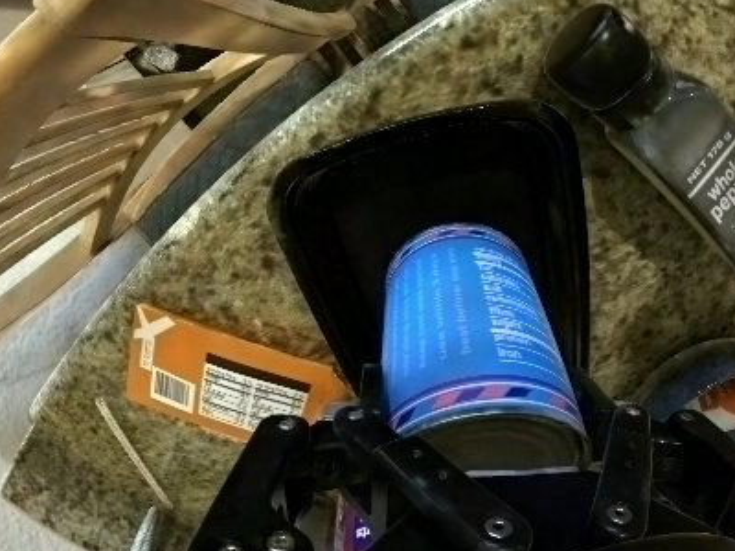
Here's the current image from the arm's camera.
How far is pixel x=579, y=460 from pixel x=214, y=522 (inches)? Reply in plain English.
~4.6 inches

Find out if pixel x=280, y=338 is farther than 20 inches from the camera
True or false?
false

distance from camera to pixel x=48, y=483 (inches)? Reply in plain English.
About 14.9 inches.

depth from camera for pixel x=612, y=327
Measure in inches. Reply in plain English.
It's roughly 11.2 inches from the lens.

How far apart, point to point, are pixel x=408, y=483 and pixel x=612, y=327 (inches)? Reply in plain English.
Estimated: 10.4 inches.

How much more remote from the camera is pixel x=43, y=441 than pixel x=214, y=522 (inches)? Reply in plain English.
Depth difference is 13.0 inches.

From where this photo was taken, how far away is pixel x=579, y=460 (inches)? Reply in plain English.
Maybe 5.0 inches.

